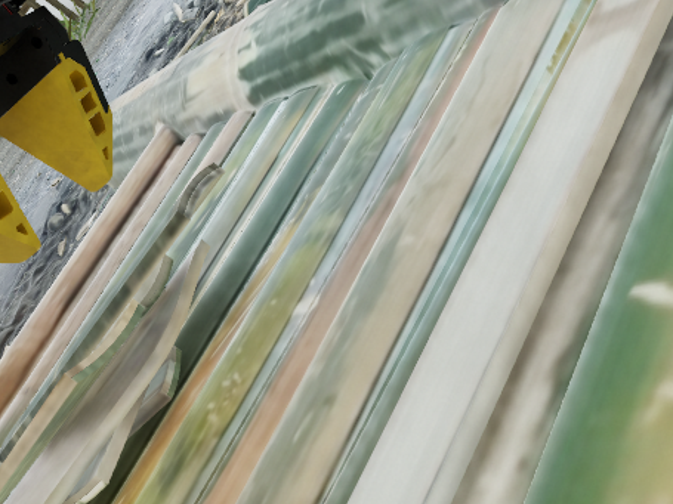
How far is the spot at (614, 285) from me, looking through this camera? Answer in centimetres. 21.0
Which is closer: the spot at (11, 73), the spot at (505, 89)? spot at (505, 89)
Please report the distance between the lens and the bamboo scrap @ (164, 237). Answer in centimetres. 41.8
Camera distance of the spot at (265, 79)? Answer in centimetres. 64.3
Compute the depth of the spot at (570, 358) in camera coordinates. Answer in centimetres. 23.7
